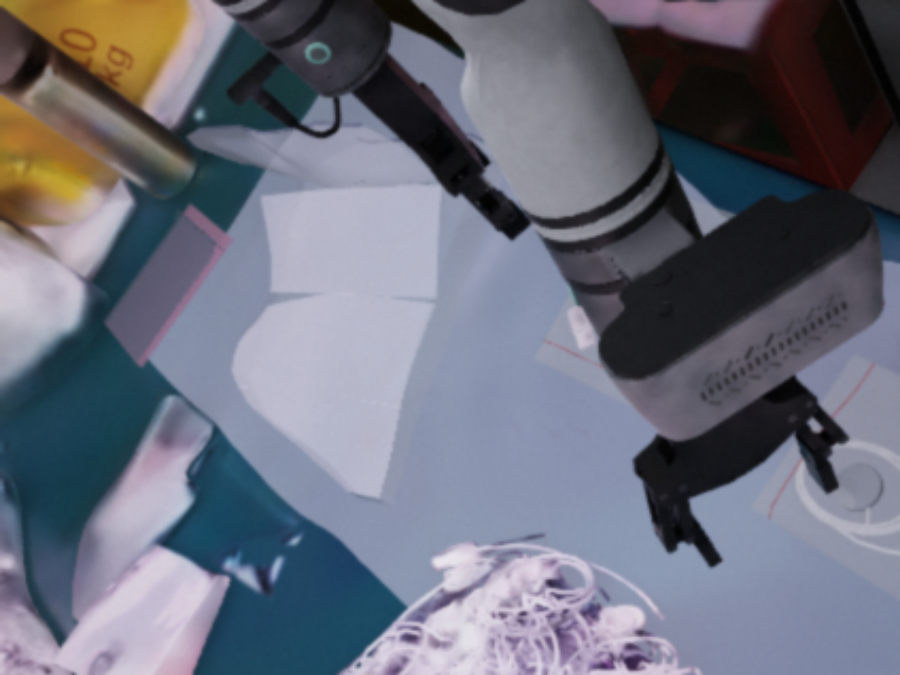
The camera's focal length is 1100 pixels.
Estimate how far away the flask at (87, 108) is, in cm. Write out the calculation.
True size ≈ 19.0 cm
Endpoints: (22, 65), (190, 177)
Size in pixels = √((190 − 22)² + (177 − 65)²) = 202 px
Distance from the camera = focal length × true size ÷ size in pixels = 1100 × 19.0 ÷ 202 = 103.5 cm
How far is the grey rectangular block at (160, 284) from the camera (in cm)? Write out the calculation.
True size ≈ 14.8 cm
Endpoints: (120, 341), (207, 218)
Size in pixels = √((207 − 120)² + (341 − 218)²) = 151 px
Distance from the camera = focal length × true size ÷ size in pixels = 1100 × 14.8 ÷ 151 = 107.8 cm
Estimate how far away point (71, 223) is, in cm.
121.8
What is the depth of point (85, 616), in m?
0.925
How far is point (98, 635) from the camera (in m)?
0.908
